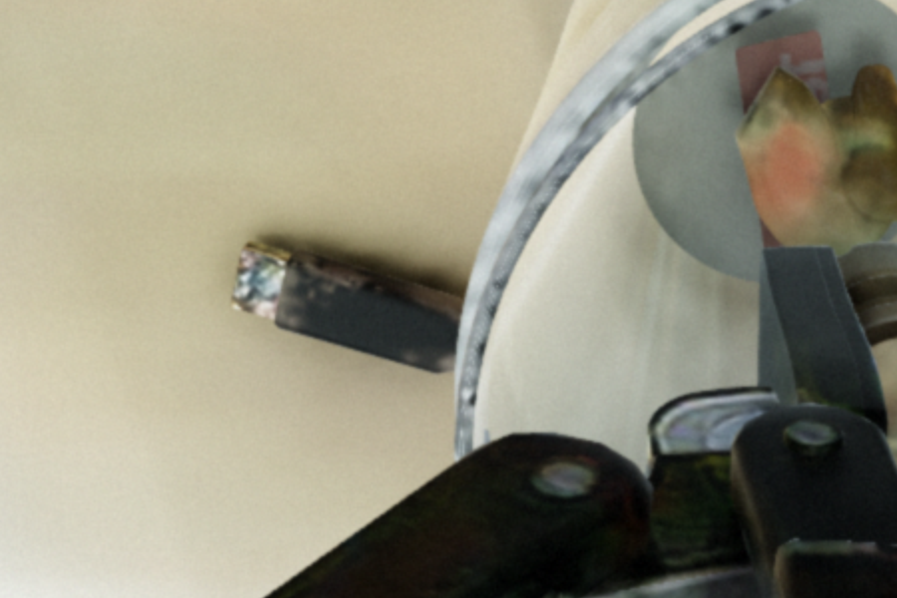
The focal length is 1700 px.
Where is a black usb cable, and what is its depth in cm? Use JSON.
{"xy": [268, 274], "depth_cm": 28.3}
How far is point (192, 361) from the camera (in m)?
0.30
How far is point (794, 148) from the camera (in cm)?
25.6
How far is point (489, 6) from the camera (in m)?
0.27
